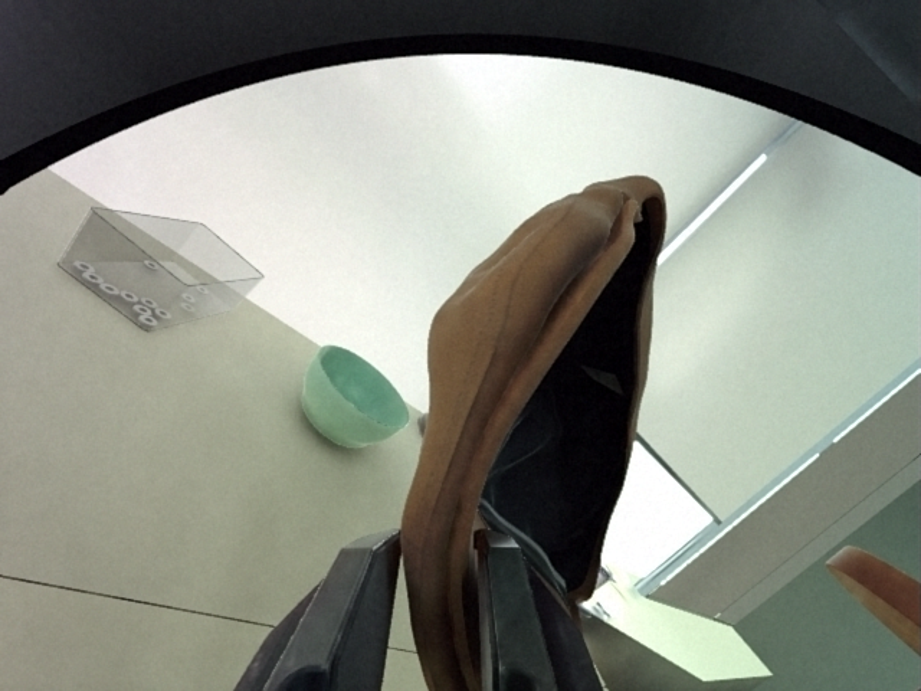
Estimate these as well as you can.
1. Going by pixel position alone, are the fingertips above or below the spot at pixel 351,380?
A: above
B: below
B
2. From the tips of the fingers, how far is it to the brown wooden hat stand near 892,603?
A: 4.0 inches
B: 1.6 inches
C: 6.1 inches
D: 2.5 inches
C
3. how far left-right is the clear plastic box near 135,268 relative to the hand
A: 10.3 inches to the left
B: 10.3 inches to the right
A
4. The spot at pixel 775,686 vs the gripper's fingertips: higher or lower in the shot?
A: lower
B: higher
A
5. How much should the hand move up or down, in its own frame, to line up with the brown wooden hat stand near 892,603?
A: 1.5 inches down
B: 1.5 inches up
A
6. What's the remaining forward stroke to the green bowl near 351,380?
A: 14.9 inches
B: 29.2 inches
A
